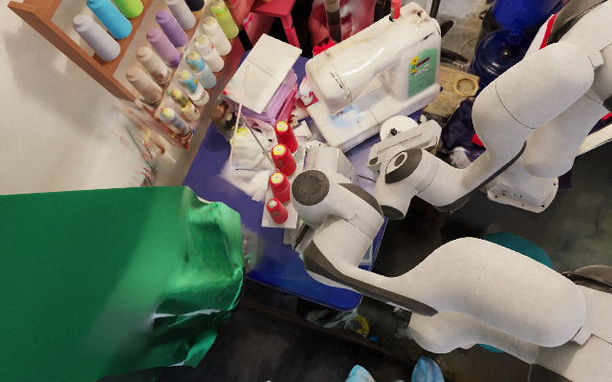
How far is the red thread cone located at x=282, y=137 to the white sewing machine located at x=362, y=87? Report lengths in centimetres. 27.2 cm
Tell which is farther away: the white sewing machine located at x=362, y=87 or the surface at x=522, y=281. The white sewing machine located at x=362, y=87
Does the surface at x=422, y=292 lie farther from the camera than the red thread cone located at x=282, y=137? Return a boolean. False
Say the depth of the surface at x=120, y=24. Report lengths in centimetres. 96.5 cm
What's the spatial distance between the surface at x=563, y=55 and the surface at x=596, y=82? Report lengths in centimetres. 8.6 cm
